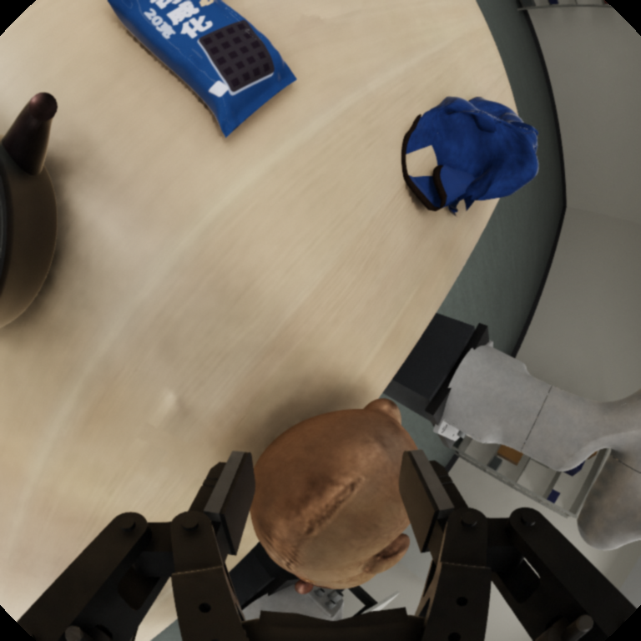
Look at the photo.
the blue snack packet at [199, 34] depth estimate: 9 centimeters.
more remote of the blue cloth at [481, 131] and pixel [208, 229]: The blue cloth at [481, 131].
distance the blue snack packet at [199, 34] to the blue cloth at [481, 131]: 27 centimeters.
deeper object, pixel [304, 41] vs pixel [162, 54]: Pixel [304, 41].
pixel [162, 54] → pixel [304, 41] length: 10 centimeters.
